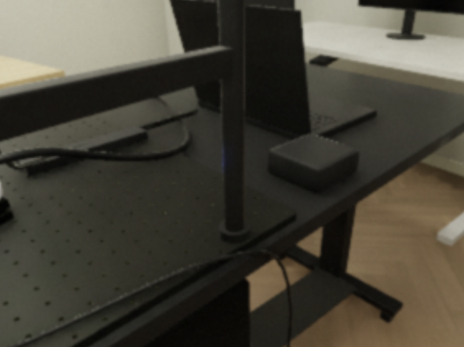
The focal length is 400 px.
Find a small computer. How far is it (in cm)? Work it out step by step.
Position in the image: (321, 166)
Edges: (271, 148), (348, 176)
Apparent size = √((348 − 271)² + (176 − 148)²) = 82 px
Actual size ≈ 13.4 cm
Distance = focal length × actual size / apparent size = 400 × 13.4 / 82 = 65.4 cm
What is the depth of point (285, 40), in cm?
67.8
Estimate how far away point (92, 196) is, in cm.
59.1
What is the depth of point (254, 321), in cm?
128.9
